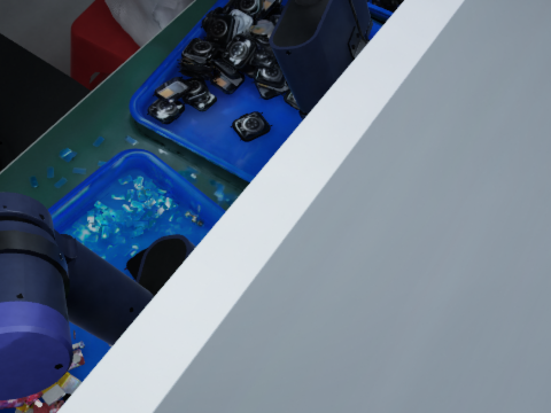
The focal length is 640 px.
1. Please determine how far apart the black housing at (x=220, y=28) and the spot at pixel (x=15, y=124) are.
0.533 metres
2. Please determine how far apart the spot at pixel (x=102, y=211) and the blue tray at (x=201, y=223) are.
0.112 metres
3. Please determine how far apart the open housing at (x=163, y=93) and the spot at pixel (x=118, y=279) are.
0.429 metres
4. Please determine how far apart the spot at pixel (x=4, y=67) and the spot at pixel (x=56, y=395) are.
0.841 metres
